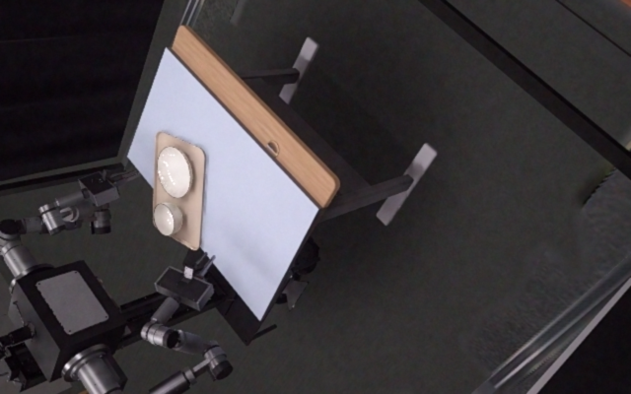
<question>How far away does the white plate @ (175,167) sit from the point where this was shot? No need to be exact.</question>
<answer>2.1 meters</answer>
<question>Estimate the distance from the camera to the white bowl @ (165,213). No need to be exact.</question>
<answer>2.2 meters</answer>
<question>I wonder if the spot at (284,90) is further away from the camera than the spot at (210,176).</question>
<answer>yes</answer>
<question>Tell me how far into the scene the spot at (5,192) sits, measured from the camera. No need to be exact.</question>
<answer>3.0 meters</answer>
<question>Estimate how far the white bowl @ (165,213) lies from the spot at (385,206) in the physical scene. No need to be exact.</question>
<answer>0.8 meters</answer>
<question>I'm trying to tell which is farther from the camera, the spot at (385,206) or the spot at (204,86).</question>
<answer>the spot at (385,206)</answer>
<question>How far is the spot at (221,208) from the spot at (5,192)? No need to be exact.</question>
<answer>1.6 meters</answer>
